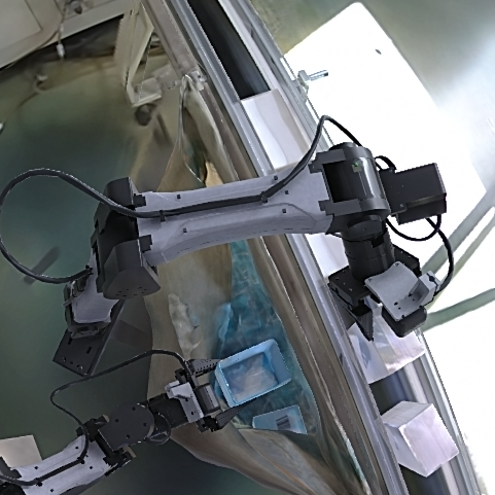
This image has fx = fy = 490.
- So how far away from us is the blue tissue packet located at column 240, row 383 in this picture? Reply in plain English.
- Roughly 77.5 cm.
- Quick check: width of the blue tissue packet located at column 240, row 383? Reply in plain English.
- Maybe 7.2 cm.
